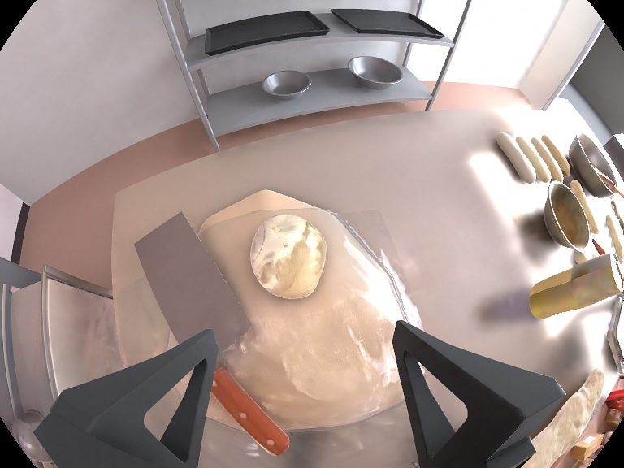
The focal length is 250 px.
From the hand camera's perspective, the flat beige dough slab at x=261, y=198 is offset from the gripper centerline by 0.017 m up.
The up/down move of the end effector in its own frame that lines it up with the spot at pixel x=285, y=136 is 0.104 m up.
Counting only the direction the gripper points, the knife at x=203, y=293 is ahead of the jaw tips by 0.128 m.
In the photo, the flat beige dough slab at x=261, y=198 is found to the left of the gripper.
Projected onto the approach axis, the distance from the fingertips to the flat beige dough slab at x=261, y=198 comes to 0.238 m.
